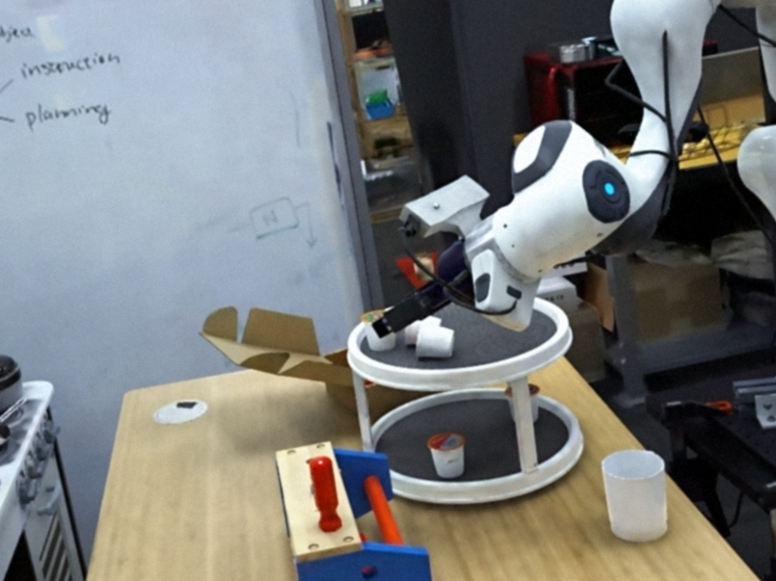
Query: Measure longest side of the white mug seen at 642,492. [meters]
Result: 0.11 m
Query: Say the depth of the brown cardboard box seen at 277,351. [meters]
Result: 1.80 m
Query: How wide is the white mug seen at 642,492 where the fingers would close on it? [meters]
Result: 0.07 m
